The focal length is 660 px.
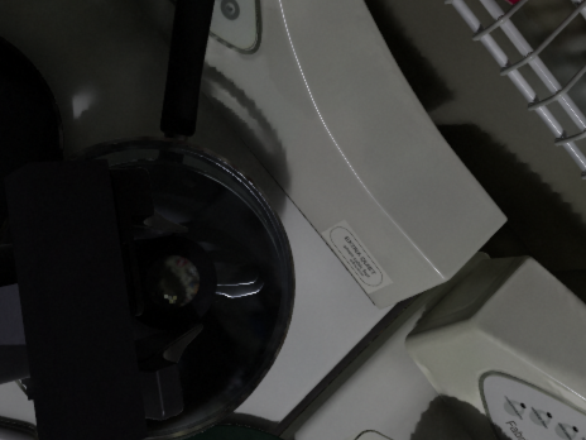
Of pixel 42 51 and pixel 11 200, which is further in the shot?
pixel 42 51

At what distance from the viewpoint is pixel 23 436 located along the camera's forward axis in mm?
515

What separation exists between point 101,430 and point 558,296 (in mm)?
474

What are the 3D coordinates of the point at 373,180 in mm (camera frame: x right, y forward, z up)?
(69, 570, 35)

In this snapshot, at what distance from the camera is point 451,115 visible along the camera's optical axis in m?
0.957

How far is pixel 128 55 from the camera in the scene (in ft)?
1.907

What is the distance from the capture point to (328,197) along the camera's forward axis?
1.944ft

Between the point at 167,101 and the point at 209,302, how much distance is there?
6.20 inches

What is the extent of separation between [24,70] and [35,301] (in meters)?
0.370

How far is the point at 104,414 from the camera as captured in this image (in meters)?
0.208

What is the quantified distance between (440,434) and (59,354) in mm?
496

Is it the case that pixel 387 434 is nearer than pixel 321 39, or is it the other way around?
pixel 321 39

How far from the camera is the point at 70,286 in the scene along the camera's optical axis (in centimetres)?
20.6

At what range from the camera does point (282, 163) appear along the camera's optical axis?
0.598 m

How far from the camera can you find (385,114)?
0.574m

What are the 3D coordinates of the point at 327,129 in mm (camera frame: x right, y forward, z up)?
(29, 555, 76)

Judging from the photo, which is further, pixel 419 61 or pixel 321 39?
pixel 419 61
